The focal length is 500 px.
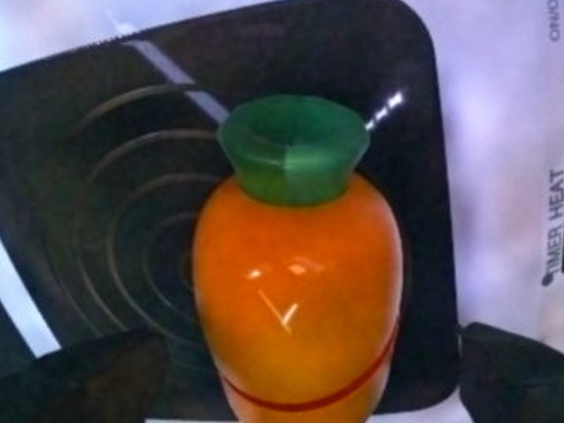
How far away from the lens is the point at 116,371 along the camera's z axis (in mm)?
77

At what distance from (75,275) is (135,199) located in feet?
0.107

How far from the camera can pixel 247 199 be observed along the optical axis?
7.4 cm

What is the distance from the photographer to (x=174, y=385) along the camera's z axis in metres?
0.140

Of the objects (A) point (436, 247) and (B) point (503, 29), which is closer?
(B) point (503, 29)

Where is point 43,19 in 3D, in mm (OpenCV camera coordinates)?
(-50, -37, 90)

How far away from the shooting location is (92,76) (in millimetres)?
94

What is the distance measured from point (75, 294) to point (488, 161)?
0.351 ft

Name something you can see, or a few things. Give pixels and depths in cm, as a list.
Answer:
- toy carrot (280, 330): 7.1 cm

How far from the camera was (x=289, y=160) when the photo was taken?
64mm

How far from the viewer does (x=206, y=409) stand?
14.5 centimetres

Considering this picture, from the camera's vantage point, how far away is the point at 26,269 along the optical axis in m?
0.126

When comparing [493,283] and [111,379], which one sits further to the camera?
[493,283]

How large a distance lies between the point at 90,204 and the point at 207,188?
0.097 ft

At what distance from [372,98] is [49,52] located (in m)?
0.066

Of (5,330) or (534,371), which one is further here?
(5,330)

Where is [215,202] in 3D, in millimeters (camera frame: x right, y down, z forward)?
(-10, -1, 78)

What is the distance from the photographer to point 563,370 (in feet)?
0.200
